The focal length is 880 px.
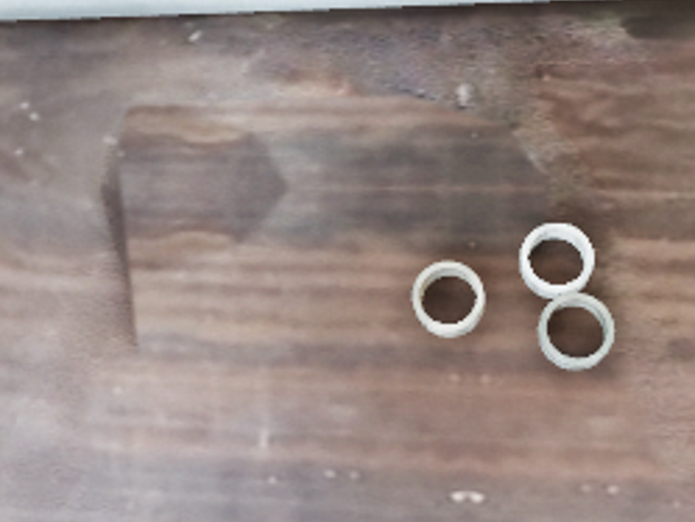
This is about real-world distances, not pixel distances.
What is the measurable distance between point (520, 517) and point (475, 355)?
47 mm

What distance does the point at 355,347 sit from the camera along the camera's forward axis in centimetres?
27.5

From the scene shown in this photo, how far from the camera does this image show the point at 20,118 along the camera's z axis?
0.314m

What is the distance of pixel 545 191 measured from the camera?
0.277m

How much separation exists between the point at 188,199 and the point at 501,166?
10.4 centimetres

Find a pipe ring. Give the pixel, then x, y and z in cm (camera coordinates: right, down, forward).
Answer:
(587, 263), at (7.1, 0.1, 25.9)

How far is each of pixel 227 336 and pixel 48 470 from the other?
69 mm

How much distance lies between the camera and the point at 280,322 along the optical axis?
0.281 meters

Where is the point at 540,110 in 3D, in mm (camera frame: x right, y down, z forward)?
(63, -49, 284)

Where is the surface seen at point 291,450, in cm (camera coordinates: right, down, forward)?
(-1.7, 5.7, 27.1)

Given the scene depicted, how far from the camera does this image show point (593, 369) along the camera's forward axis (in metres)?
0.262

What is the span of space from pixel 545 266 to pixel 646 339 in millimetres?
36

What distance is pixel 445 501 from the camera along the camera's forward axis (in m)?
0.260

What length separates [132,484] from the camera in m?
0.276

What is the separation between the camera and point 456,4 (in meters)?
0.298
